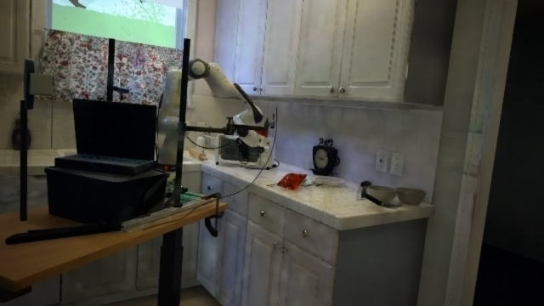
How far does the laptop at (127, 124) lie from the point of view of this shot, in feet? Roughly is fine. 6 feet
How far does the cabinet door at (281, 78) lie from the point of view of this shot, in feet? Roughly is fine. 8 feet
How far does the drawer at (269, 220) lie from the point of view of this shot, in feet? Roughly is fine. 6 feet
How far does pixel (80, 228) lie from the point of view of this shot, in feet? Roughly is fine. 5 feet
